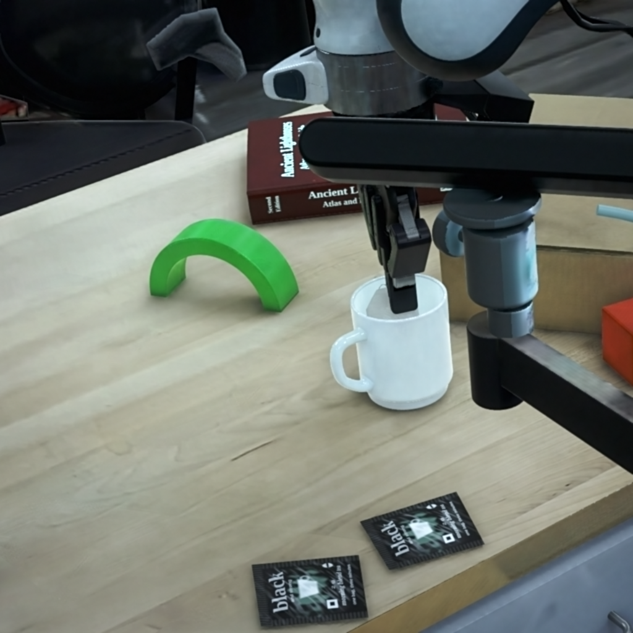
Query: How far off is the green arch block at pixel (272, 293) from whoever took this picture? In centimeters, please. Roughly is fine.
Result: Maybe 138 cm.
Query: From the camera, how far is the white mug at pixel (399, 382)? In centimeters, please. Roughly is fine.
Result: The depth is 120 cm.
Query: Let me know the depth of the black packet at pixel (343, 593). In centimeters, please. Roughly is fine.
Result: It's about 103 cm away.
